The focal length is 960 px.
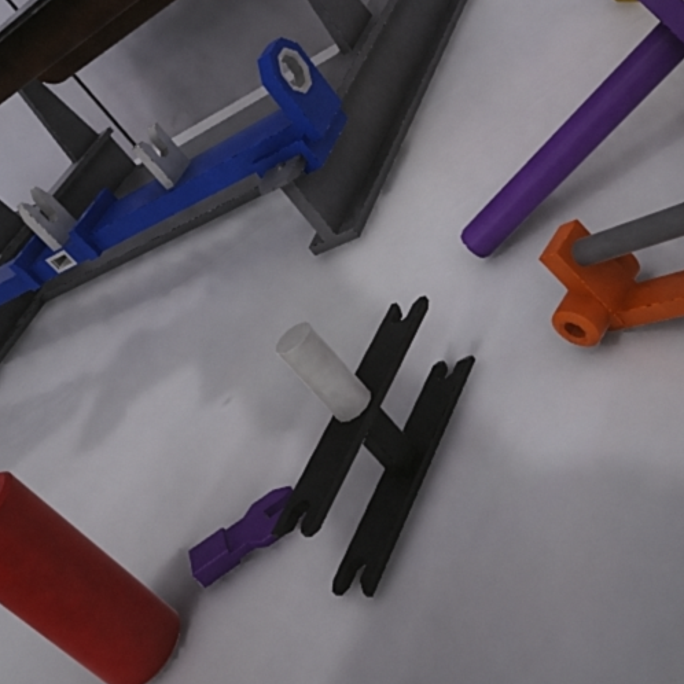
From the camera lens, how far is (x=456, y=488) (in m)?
0.27

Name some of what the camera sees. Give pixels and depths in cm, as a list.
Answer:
- wheel [569, 146]: 32.4 cm
- roller [102, 629]: 28.4 cm
- orange mechanical component [605, 300]: 26.9 cm

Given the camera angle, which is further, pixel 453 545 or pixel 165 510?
pixel 165 510

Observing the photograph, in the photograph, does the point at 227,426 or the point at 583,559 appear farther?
the point at 227,426

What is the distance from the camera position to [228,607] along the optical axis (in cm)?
29.9

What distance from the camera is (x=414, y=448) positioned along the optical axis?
289mm

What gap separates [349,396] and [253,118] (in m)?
0.46

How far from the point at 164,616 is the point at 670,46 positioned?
240 millimetres

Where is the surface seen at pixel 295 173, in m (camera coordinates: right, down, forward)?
(-0.020, -0.074, 0.418)

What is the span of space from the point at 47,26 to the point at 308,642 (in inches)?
16.49

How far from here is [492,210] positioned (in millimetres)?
341

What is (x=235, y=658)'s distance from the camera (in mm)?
280

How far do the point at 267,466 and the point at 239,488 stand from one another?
13 millimetres

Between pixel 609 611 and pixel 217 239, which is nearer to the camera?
pixel 609 611

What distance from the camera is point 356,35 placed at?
502 mm

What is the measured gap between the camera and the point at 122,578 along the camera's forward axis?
0.961ft

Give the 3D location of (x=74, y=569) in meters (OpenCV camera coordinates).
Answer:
(-0.078, 0.066, 0.279)

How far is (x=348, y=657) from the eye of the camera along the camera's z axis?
0.826 ft
